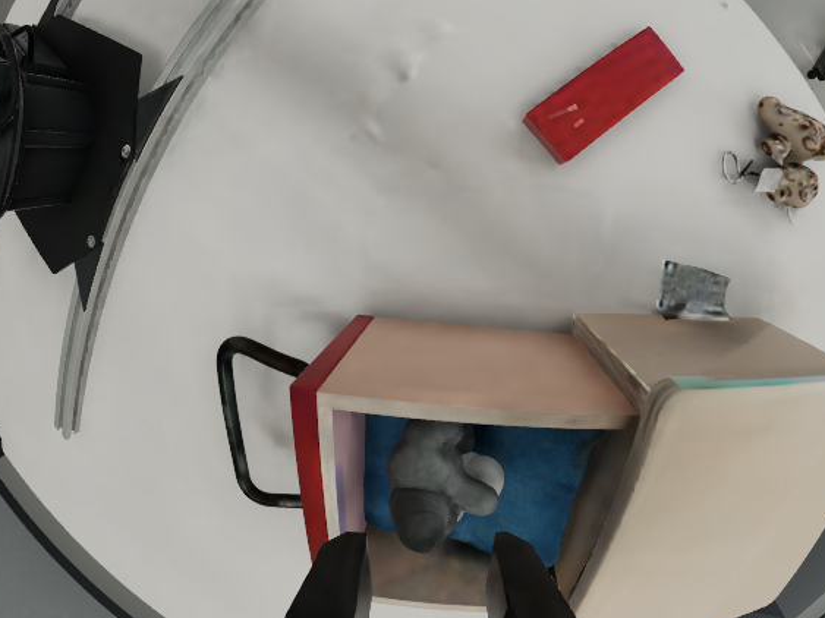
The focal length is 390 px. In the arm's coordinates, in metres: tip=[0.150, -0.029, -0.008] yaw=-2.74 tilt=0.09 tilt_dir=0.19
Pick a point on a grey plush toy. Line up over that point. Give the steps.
Grey plush toy: pixel (422, 466)
Going straight down, the gripper lands at: (431, 548)
Error right in the picture ~ -0.004 m
Error up in the picture ~ 0.010 m
Picture right, in the arm's axes = (cos(yaw), sin(yaw)) = (cos(-2.74), sin(-2.74)) = (-0.920, -0.391)
Picture up, in the arm's axes = (-sin(yaw), cos(yaw)) = (0.391, -0.920)
Move = error right * picture right + error up * picture up = -0.004 * (-0.920, -0.391) + 0.010 * (0.391, -0.920) = (0.008, -0.008) m
Goal = tip + move = (0.150, -0.029) + (0.008, -0.008) = (0.158, -0.037) m
Length of the move = sqrt(0.008**2 + (-0.008)**2) = 0.011 m
Already lined up (within 0.02 m)? 0.011 < 0.02, so yes
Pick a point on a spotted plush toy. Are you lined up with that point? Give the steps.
Spotted plush toy: pixel (793, 186)
Going straight down, the gripper lands at: (431, 548)
Error right in the picture ~ 0.196 m
Error up in the picture ~ 0.126 m
Picture right, in the arm's axes = (cos(yaw), sin(yaw)) = (cos(-2.74), sin(-2.74)) = (-0.920, -0.391)
Picture up, in the arm's axes = (-sin(yaw), cos(yaw)) = (0.391, -0.920)
Move = error right * picture right + error up * picture up = 0.196 * (-0.920, -0.391) + 0.126 * (0.391, -0.920) = (-0.131, -0.193) m
Goal = tip + move = (0.150, -0.029) + (-0.131, -0.193) = (0.019, -0.222) m
Length of the move = sqrt((-0.131)**2 + (-0.193)**2) = 0.233 m
Lined up (within 0.02 m)? 0.233 >= 0.02, so no
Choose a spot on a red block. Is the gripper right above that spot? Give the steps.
Red block: pixel (641, 66)
Going straight down, the gripper lands at: (431, 548)
Error right in the picture ~ 0.095 m
Error up in the picture ~ 0.173 m
Picture right, in the arm's axes = (cos(yaw), sin(yaw)) = (cos(-2.74), sin(-2.74)) = (-0.920, -0.391)
Picture up, in the arm's axes = (-sin(yaw), cos(yaw)) = (0.391, -0.920)
Move = error right * picture right + error up * picture up = 0.095 * (-0.920, -0.391) + 0.173 * (0.391, -0.920) = (-0.020, -0.196) m
Goal = tip + move = (0.150, -0.029) + (-0.020, -0.196) = (0.130, -0.225) m
Length of the move = sqrt((-0.020)**2 + (-0.196)**2) = 0.197 m
Lined up (within 0.02 m)? 0.197 >= 0.02, so no
